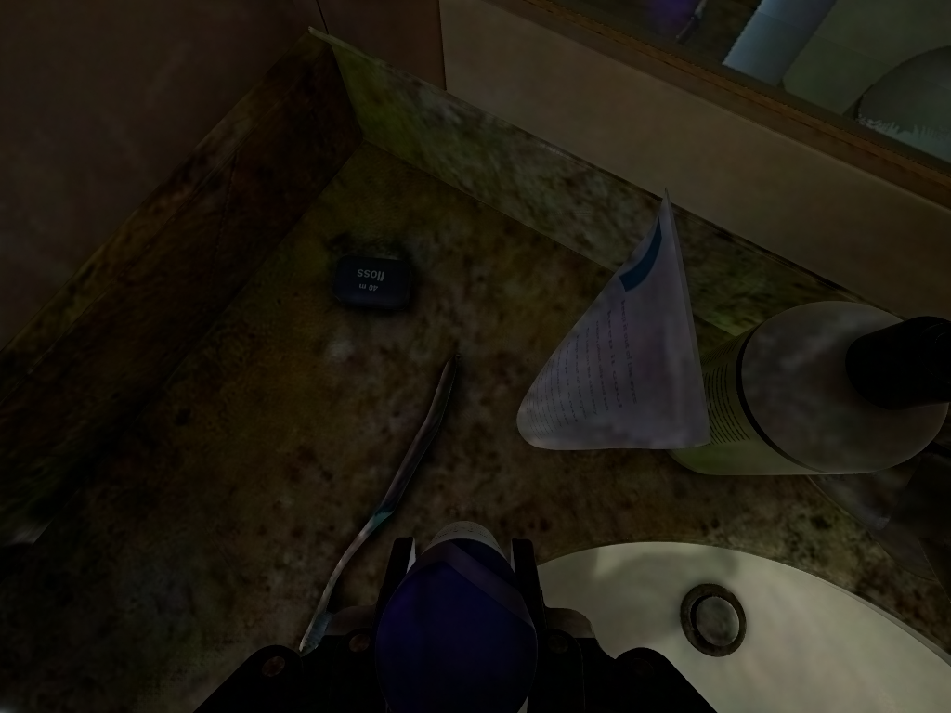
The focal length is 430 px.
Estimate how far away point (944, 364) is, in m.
0.126
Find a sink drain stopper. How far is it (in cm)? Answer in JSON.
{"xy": [713, 613], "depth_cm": 37.2}
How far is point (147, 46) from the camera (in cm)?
19.3
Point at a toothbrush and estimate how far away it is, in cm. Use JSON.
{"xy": [444, 384], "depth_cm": 26.6}
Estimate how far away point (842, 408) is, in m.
0.146
